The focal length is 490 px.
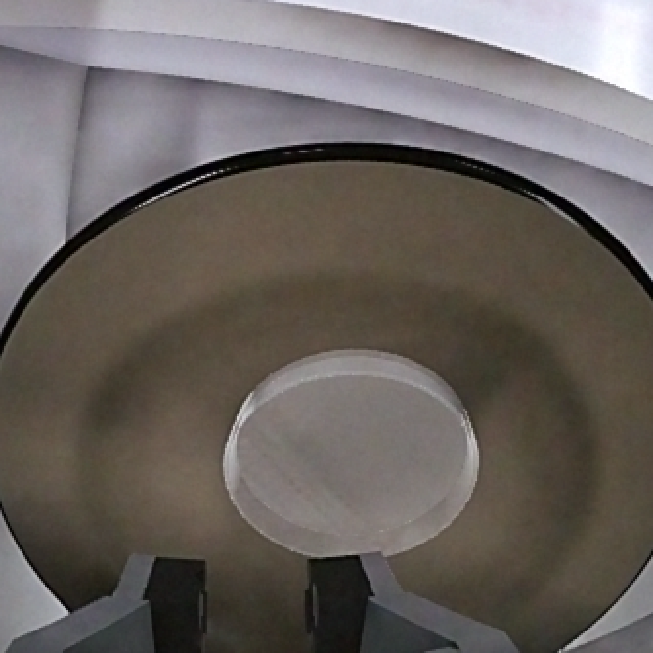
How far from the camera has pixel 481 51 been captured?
2.13 inches

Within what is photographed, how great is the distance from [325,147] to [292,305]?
45 millimetres

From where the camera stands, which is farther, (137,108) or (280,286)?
(137,108)

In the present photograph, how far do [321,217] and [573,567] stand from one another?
0.491 feet

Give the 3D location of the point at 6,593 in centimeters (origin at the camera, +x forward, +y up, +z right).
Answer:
(19.6, -15.2, -15.7)

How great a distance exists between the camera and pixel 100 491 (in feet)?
0.495

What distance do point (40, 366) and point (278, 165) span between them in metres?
0.088

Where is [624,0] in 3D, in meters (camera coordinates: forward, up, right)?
(0.046, 0.039, 0.042)

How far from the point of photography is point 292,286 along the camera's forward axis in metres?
0.119

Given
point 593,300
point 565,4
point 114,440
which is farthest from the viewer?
point 114,440

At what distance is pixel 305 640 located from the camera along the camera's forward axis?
0.179 meters

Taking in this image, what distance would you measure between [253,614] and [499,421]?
124 mm

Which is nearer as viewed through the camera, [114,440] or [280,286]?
[280,286]

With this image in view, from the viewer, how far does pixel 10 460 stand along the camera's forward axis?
133 mm

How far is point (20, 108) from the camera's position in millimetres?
131

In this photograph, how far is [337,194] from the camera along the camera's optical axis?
101mm

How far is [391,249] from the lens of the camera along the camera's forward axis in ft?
0.360
